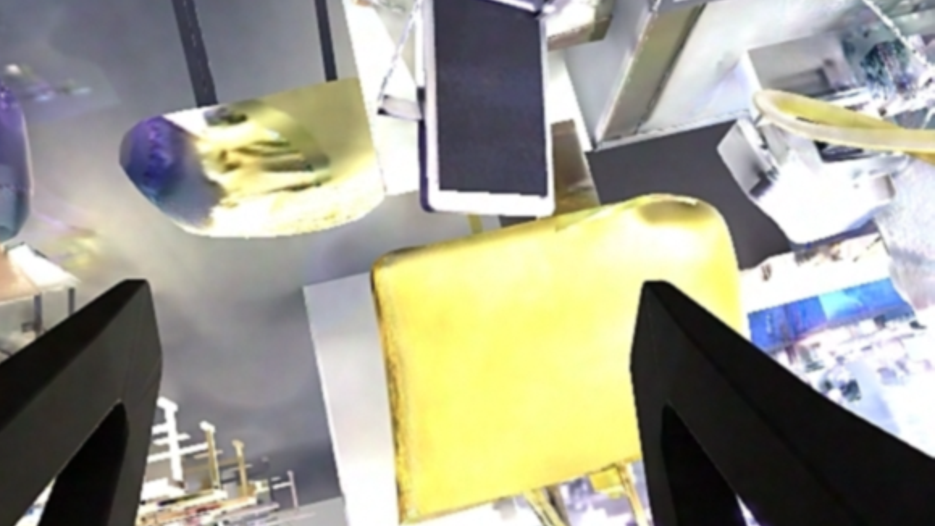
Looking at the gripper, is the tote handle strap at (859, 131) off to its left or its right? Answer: To bring the tool in line with the tote handle strap at (859, 131), nudge it right.
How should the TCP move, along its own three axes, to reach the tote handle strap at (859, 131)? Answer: The TCP reaches the tote handle strap at (859, 131) after a tool-frame translation of 212 millimeters to the right, 150 millimeters down and 298 millimeters forward.
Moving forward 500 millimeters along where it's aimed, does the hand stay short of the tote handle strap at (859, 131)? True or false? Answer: False.
